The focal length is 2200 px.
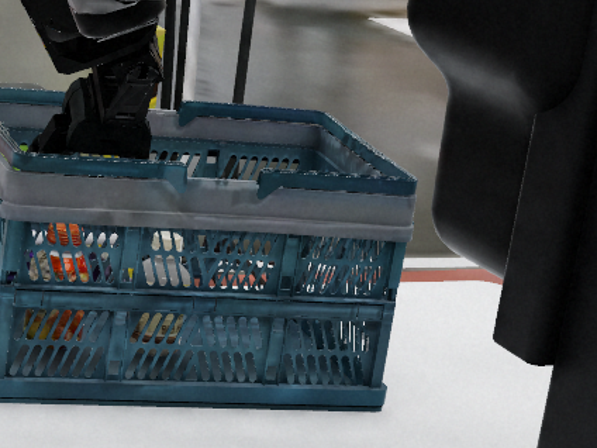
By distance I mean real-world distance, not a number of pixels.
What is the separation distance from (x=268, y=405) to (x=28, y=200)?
13.67 inches

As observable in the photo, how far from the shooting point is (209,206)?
2202mm

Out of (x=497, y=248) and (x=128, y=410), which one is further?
(x=128, y=410)

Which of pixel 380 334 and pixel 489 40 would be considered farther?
pixel 380 334

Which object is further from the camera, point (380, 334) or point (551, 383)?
point (380, 334)

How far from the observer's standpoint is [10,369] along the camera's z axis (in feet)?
7.436

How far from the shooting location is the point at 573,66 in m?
1.550

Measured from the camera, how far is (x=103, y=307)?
7.206ft

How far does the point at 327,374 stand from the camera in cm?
240.9

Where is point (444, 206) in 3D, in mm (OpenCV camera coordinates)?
(113, -14, 1718)

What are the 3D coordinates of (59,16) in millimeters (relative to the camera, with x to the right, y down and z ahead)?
(-204, -177, 1879)

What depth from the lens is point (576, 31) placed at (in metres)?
1.543

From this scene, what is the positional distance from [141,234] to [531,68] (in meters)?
0.713

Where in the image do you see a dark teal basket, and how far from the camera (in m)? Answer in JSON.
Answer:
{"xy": [297, 343], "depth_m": 2.495}

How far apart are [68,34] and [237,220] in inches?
10.96

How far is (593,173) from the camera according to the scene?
1572 millimetres

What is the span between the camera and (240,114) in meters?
2.495

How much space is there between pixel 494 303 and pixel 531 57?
125.0 centimetres
